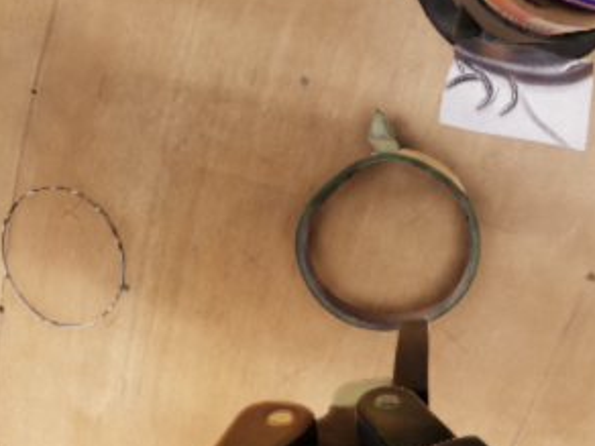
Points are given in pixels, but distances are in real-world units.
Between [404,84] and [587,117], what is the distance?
8.7 cm

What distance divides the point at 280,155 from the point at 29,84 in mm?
142

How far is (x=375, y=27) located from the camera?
296mm

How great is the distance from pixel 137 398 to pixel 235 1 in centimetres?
22.0

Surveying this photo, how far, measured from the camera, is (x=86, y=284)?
1.164ft

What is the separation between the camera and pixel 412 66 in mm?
298

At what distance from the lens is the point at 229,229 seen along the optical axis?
0.332 meters

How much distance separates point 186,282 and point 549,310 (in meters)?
0.185

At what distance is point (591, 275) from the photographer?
0.306m

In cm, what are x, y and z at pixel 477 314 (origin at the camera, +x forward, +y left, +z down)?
(32.1, -8.9, 4.6)

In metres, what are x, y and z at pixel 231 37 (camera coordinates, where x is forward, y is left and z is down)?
(0.309, 0.033, -0.087)

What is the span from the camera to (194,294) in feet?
1.130

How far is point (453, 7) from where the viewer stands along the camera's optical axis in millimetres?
279

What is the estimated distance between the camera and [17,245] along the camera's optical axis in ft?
1.172
